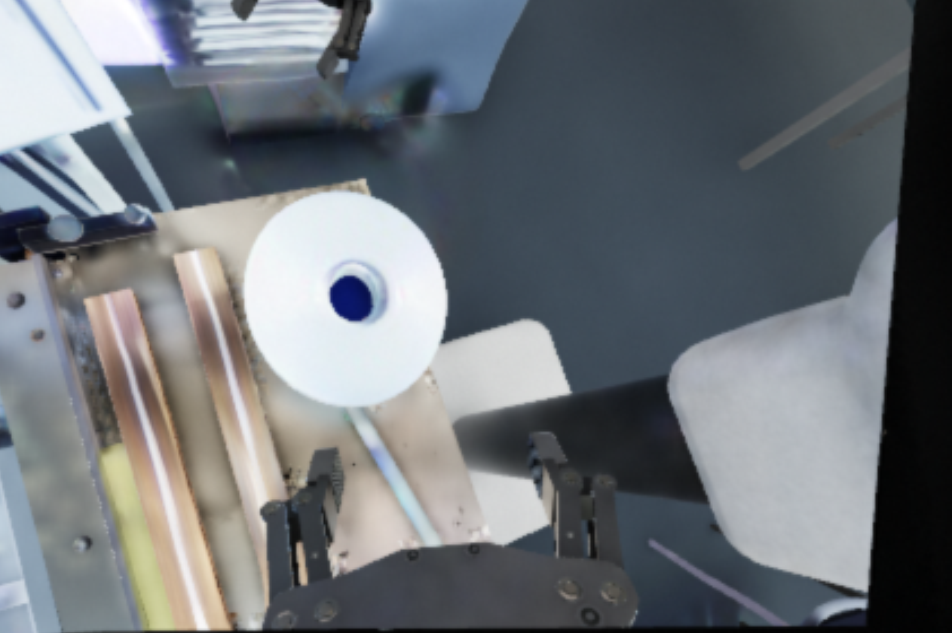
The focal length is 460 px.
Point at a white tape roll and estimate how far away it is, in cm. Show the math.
Position in the image: (347, 247)
Edges: (344, 192), (344, 406)
Apparent size = 406 − 192 = 214 px
Physical size ≈ 15.6 cm
Distance from the camera = focal length × physical size / apparent size = 460 × 15.6 / 214 = 33.5 cm
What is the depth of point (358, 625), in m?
0.109
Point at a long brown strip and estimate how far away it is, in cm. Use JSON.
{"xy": [195, 600], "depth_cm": 33.1}
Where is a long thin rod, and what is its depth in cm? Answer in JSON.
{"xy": [385, 455], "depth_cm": 38.3}
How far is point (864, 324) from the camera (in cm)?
22.7
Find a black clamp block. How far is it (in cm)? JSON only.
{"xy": [118, 222], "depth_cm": 35.6}
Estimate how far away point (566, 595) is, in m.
0.111
